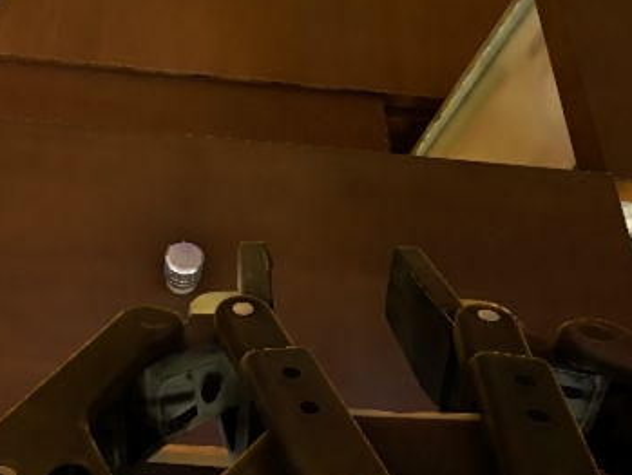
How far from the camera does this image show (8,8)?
0.50 m

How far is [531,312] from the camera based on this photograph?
0.23 metres

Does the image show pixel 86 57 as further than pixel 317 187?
Yes

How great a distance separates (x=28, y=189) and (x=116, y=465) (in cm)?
14.0

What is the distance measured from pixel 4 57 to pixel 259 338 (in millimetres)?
482

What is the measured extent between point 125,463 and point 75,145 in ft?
0.49

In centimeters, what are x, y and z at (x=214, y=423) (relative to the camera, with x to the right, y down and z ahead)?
(-3.2, 5.9, 18.3)

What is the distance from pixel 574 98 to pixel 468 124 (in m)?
0.15

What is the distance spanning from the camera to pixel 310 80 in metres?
0.55

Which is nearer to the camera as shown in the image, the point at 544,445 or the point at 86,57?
the point at 544,445

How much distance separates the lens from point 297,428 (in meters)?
0.08

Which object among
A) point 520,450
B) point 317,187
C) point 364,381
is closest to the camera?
point 520,450

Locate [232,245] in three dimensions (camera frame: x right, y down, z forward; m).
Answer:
(-0.031, 0.003, 0.215)

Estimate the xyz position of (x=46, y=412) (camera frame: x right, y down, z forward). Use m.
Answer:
(-0.041, 0.027, 0.084)

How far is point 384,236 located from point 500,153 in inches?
8.22

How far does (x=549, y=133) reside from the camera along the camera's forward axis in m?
0.37

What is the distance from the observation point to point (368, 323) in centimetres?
21.4

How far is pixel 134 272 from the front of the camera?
20.0 centimetres

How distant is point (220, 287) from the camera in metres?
0.21

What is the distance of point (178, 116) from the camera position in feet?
1.64

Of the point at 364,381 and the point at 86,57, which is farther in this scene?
the point at 86,57

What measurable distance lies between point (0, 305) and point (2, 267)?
14 millimetres

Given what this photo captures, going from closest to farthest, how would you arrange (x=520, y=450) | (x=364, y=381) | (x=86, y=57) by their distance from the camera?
1. (x=520, y=450)
2. (x=364, y=381)
3. (x=86, y=57)
